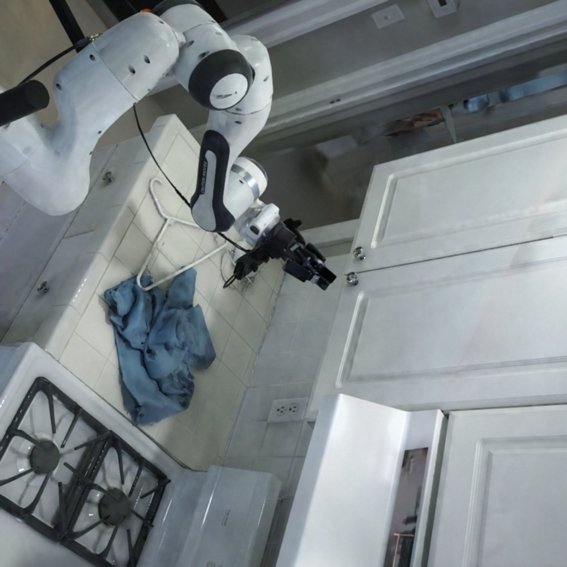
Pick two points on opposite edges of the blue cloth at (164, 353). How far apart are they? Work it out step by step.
Real span: about 30.9 cm
Edge pixels: (152, 287), (176, 413)
Apparent span = sqrt((176 - 152)^2 + (413 - 287)^2) = 128 px
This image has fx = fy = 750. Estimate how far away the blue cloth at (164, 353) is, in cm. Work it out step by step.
Depth = focal length * real span / apparent span = 750 * 30.9 / 128 = 181.1 cm
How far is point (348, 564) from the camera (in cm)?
115.4
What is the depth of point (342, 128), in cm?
304.8
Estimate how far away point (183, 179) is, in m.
2.016
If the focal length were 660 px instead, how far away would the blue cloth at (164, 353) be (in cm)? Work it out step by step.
Depth = focal length * real span / apparent span = 660 * 30.9 / 128 = 159.3 cm
